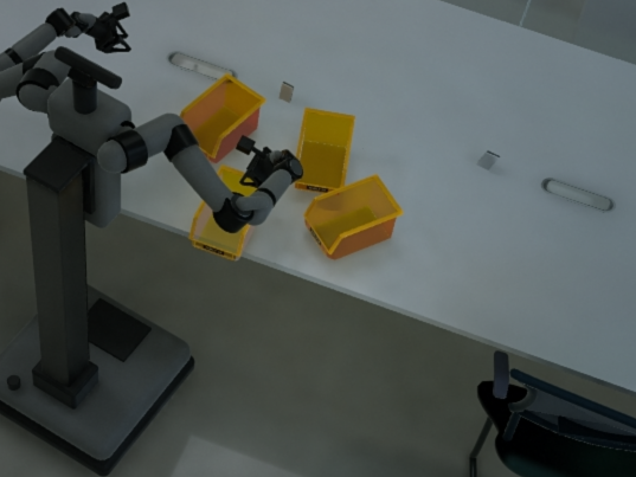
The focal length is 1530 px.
Question: Distance between the yellow-orange bin at pixel (352, 208) and the cable port at pixel (217, 72) please
(in m)
Answer: 0.64 m

Question: Find the depth of the yellow-orange bin at pixel (352, 208). (in m)
Answer: I'd say 4.36 m.

Question: i need the depth for the cable port at pixel (217, 72)
(in m)
Answer: I'd estimate 4.63 m.

Question: Would pixel (320, 310) be more than 10 m from the camera in this shot? Yes or no?
Answer: no

Question: By how much does the camera's distance to pixel (437, 368) exceed its distance to pixel (179, 165) in m?
Answer: My estimate is 1.20 m.

Question: Does the mesh chair at pixel (552, 427) fall at a range of less than 2 m from the camera? Yes or no?
Answer: no

